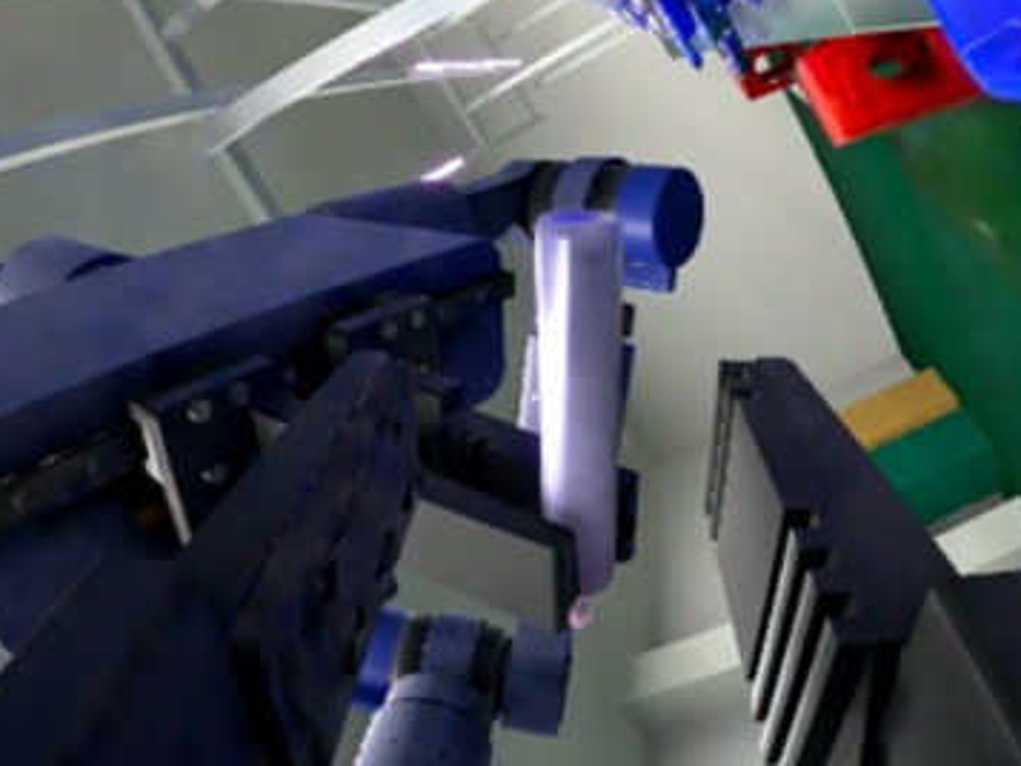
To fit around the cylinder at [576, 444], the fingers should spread 1 cm.
